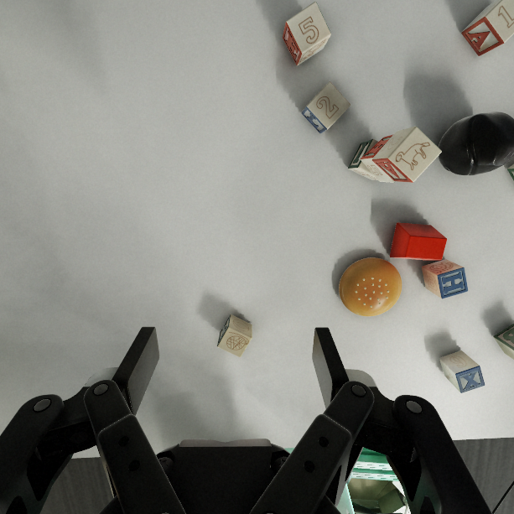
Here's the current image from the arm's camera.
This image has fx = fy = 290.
Prompt: Starting from the current fingertip position, how should the arm move in the gripper frame to reach the cube at (499, 27)? Tell me briefly.
Response: Should be 227 mm right, 195 mm up and 161 mm forward.

Prompt: From the fingertips, how far forward (along the gripper axis) is the alphabet block at (447, 283)? Tell me briefly.
Response: 132 mm ahead.

Prompt: up or down in the picture so the gripper points at the surface at (289, 143)
Tell me briefly.
Response: Up from the camera's view.

Prompt: What is the Euclidean distance from the gripper fingertips to the surface at (322, 267)? Answer in a sentence.
Response: Distance is 192 mm.

Prompt: How far must the end effector move forward until its tips are level with the surface at (344, 209)? Tell me briefly.
Response: The surface at (344, 209): 172 mm.

Prompt: In the wrist camera image, what side-to-side and up-down translation aligns the tool tip with the surface at (344, 209)? Reply in plain English.
Response: 114 mm right and 29 mm up in the gripper's own frame.

Prompt: How far apart sideways are the gripper tips and the alphabet block at (447, 283), and in what direction? Answer in a sentence.
Response: It's 221 mm right.

Prompt: In order to align with the surface at (289, 143), should the arm translate left or right? Answer in a sentence.
Response: For the surface at (289, 143), it's right.

